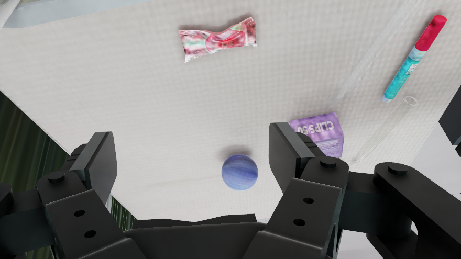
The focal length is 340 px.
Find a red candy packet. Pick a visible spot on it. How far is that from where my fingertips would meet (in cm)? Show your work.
Where the fingertips would meet: pixel (192, 146), depth: about 15.3 cm
Red candy packet: pixel (212, 43), depth: about 37.7 cm
Forward = object depth - fingertip depth = 37.7 - 15.3 = 22.4 cm
Right of the fingertips: about 2.2 cm
Down from the fingertips: about -8.7 cm
Distance = sqrt(forward^2 + right^2 + down^2) = sqrt(22.4^2 + 2.2^2 + (-8.7)^2) = 24.1 cm
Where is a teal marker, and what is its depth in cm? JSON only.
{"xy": [403, 74], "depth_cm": 44.2}
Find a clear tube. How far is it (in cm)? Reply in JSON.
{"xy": [413, 102], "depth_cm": 50.3}
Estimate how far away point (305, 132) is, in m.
0.517
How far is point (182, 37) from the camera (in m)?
0.382
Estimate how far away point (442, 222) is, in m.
0.079
